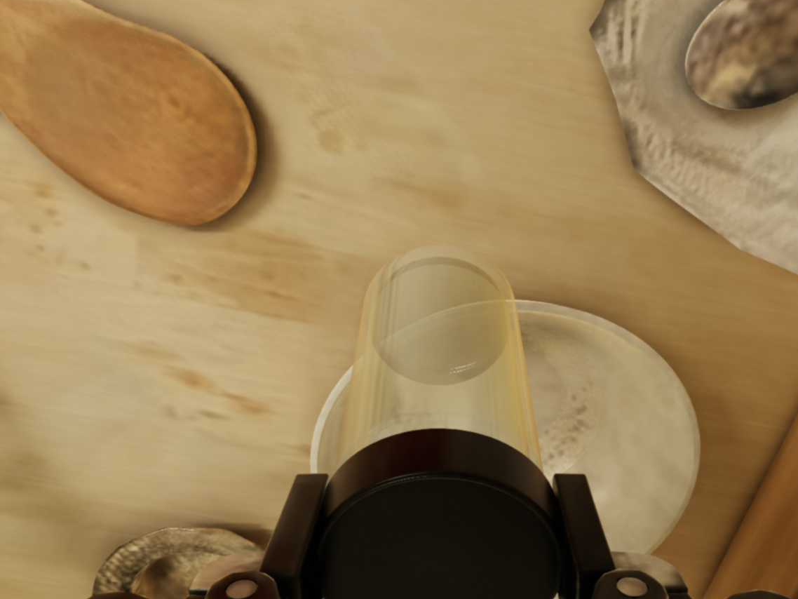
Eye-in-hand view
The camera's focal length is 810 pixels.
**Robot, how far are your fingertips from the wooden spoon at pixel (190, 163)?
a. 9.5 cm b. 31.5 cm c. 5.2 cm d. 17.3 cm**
d

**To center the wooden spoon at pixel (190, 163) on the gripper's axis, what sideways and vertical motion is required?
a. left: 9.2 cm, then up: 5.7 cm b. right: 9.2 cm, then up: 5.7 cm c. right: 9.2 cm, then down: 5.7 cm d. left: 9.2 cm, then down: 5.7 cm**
a

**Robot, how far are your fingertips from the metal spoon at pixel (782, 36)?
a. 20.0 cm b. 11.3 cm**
a

